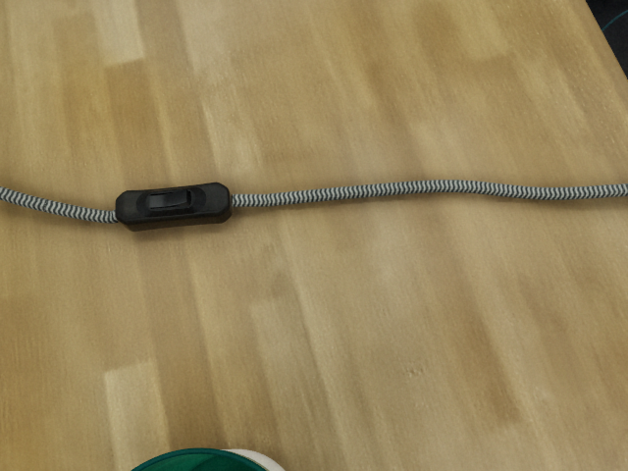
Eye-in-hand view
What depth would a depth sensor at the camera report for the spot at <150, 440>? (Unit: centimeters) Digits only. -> 26.6
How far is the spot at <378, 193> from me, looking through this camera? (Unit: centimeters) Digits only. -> 30.3
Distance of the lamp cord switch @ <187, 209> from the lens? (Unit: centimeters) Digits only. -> 28.6
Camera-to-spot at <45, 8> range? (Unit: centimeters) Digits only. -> 35.1
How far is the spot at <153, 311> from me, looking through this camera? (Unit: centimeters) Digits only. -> 28.7
